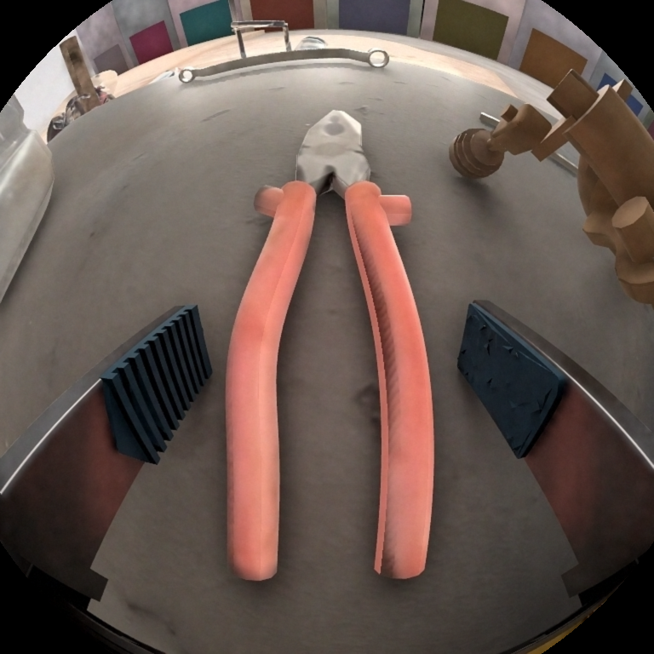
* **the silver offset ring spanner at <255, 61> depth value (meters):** 0.198
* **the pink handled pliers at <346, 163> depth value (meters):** 0.102
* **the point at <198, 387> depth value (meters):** 0.073
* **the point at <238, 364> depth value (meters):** 0.067
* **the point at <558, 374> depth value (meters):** 0.036
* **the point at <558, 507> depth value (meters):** 0.029
